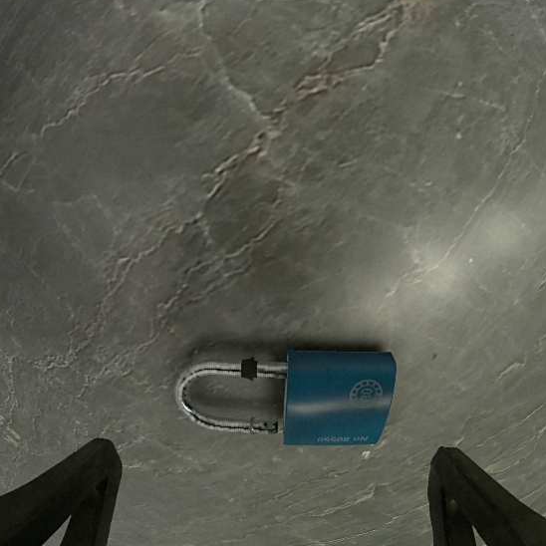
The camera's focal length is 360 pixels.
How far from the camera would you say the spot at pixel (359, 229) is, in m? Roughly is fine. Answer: Roughly 0.10 m from the viewpoint.
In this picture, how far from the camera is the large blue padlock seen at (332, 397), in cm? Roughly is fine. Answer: I'd estimate 11 cm.
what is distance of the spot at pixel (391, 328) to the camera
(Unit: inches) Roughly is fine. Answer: Roughly 4 in.
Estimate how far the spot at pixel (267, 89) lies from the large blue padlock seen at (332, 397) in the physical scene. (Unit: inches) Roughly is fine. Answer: roughly 4 in
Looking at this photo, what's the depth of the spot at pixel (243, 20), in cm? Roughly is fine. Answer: Maybe 8 cm.
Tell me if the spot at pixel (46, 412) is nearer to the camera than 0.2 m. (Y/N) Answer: Y
